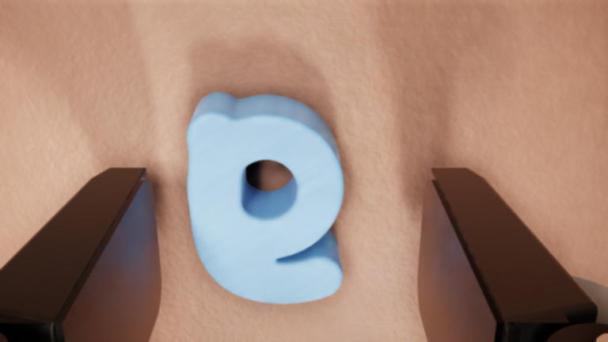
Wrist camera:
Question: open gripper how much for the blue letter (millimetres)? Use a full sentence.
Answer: A grasp on the blue letter requires a jaw opening of about 22 mm.

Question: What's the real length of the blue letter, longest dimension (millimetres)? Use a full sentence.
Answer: Taking its longest dimension, the blue letter measures about 32 mm.

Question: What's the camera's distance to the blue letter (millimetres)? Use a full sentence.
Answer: In this image, the depth of the blue letter is roughly 99 mm.

